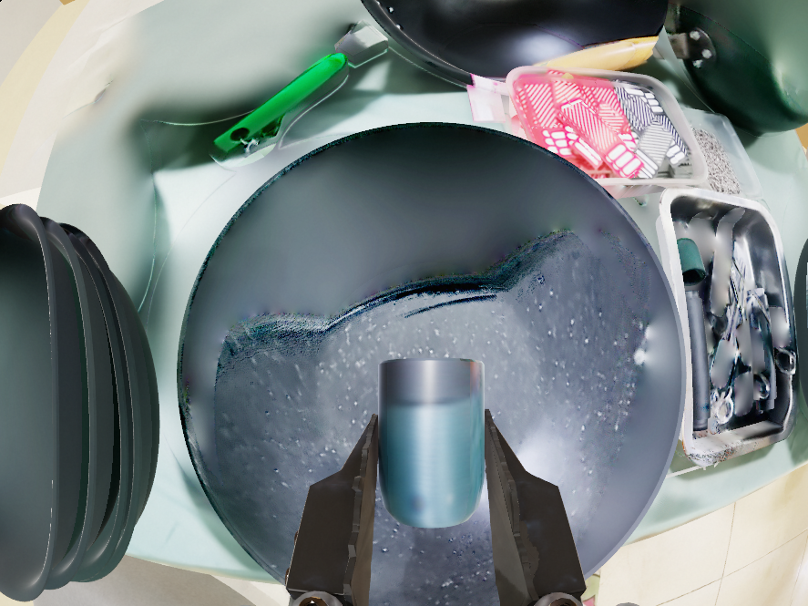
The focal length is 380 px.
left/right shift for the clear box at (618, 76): right: 7.5 inches
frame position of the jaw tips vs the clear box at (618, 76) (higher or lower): lower
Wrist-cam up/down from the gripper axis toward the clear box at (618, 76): up
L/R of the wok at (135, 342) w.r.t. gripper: left
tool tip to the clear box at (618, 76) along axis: 11.1 inches
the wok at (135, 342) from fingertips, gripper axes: left: 8.5 inches, then down: 1.4 inches, then forward: 4.4 inches
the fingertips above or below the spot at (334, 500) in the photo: above
